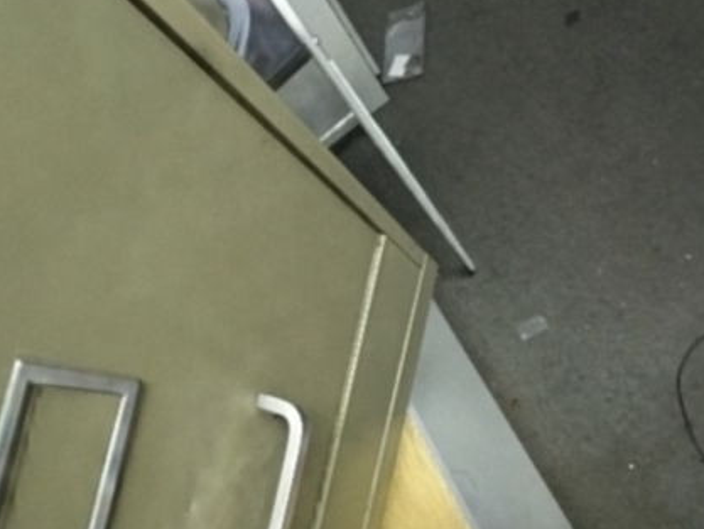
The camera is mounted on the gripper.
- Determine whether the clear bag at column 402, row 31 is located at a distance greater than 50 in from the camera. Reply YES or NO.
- YES.
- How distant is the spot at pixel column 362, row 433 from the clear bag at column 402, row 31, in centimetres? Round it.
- 161 cm.
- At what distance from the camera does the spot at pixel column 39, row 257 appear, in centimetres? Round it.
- 16 cm.
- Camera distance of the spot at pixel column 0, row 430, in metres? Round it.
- 0.15 m.
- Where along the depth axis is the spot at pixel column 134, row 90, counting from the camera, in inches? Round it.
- 8 in.
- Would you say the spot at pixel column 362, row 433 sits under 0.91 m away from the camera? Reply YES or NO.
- YES.
